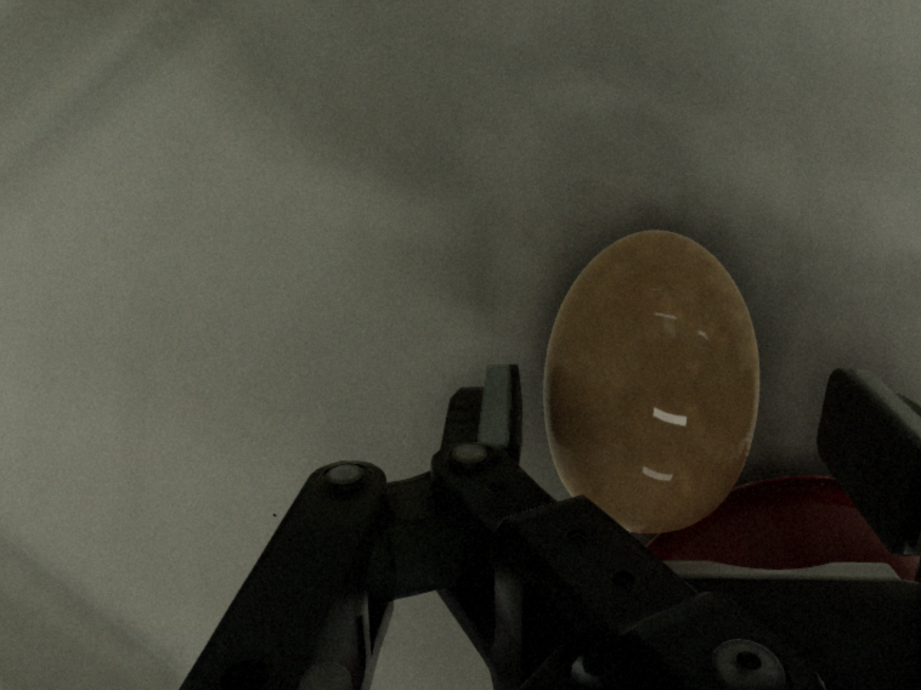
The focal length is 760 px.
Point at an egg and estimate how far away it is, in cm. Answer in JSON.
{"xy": [685, 409], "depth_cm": 13.8}
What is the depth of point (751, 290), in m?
0.175
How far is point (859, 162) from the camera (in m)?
0.163
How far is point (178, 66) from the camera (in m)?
0.153
